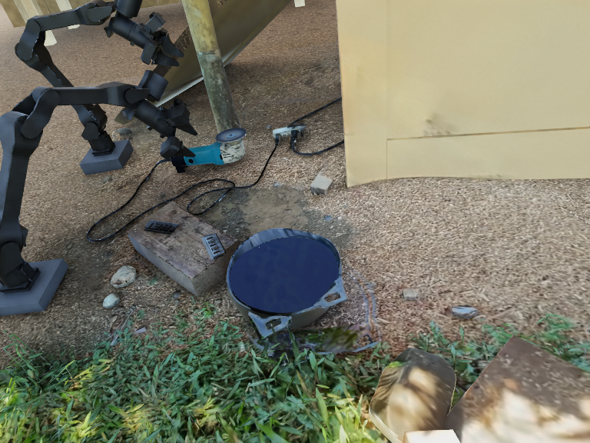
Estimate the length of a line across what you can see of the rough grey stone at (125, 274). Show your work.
Physical span ≈ 5.9 cm
Edge pixels: (115, 287), (132, 267)
Span in pixels = sqrt((132 - 115)^2 + (287 - 267)^2) = 26 px
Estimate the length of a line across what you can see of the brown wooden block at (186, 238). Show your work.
Physical span ≈ 15.8 cm
Edge pixels: (163, 272), (200, 218)
Span in pixels = sqrt((200 - 163)^2 + (272 - 218)^2) = 65 px
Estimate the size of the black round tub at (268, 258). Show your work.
Physical span ≈ 23.7 cm
Edge pixels: (229, 297), (340, 258)
Span in pixels = sqrt((340 - 229)^2 + (297 - 258)^2) = 118 px
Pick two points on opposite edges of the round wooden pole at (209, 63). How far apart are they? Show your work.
Physical span ≈ 7.0 cm
Edge pixels: (200, 66), (221, 60)
Span in pixels = sqrt((221 - 200)^2 + (66 - 60)^2) = 22 px
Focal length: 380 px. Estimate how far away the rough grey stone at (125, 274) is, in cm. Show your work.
Depth = focal length * physical span / span in pixels = 380 * 5.9 / 26 = 86.2 cm
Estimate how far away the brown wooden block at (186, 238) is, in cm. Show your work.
Depth = focal length * physical span / span in pixels = 380 * 15.8 / 65 = 92.4 cm
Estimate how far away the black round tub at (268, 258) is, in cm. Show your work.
Depth = focal length * physical span / span in pixels = 380 * 23.7 / 118 = 76.3 cm
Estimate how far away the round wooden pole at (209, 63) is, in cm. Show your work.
Depth = focal length * physical span / span in pixels = 380 * 7.0 / 22 = 120.9 cm
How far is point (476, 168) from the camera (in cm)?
96.9
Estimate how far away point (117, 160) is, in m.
1.339
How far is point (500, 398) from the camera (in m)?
0.529
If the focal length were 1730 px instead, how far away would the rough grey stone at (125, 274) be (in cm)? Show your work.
Depth = focal length * physical span / span in pixels = 1730 * 5.9 / 26 = 392.6 cm
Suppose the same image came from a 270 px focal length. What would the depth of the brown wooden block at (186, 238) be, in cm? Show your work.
Depth = focal length * physical span / span in pixels = 270 * 15.8 / 65 = 65.6 cm
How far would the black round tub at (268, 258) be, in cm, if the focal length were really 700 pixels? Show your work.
Depth = focal length * physical span / span in pixels = 700 * 23.7 / 118 = 140.6 cm
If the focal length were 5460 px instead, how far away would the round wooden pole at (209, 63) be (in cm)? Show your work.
Depth = focal length * physical span / span in pixels = 5460 * 7.0 / 22 = 1737.3 cm
